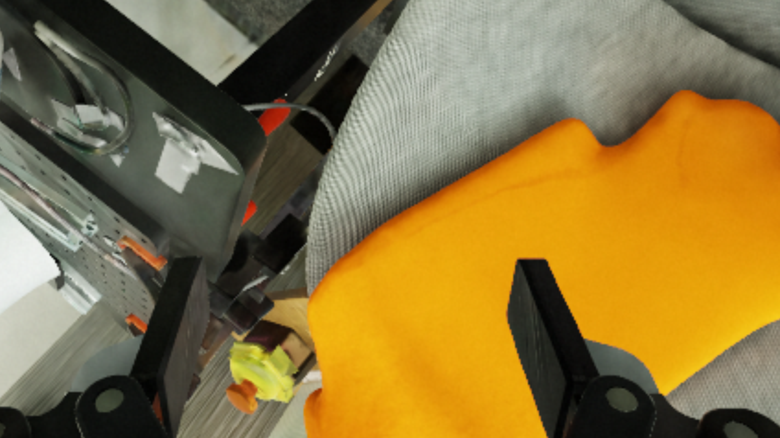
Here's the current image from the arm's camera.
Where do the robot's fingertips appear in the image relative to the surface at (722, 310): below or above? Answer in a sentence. The robot's fingertips appear above the surface at (722, 310) in the image.
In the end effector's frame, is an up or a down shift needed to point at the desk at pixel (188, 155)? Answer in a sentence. Move the gripper down.
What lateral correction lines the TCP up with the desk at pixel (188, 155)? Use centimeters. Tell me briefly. Should be 8.8 cm to the left.
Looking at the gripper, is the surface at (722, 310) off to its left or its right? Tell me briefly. Hmm, right.
